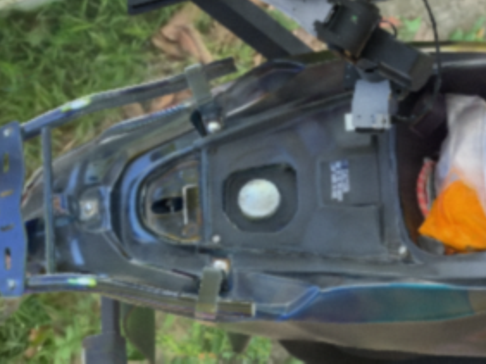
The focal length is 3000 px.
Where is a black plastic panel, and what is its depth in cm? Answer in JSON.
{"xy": [321, 137], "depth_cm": 447.9}
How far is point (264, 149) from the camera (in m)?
4.485
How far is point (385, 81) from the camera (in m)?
4.343
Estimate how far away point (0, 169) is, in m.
4.450
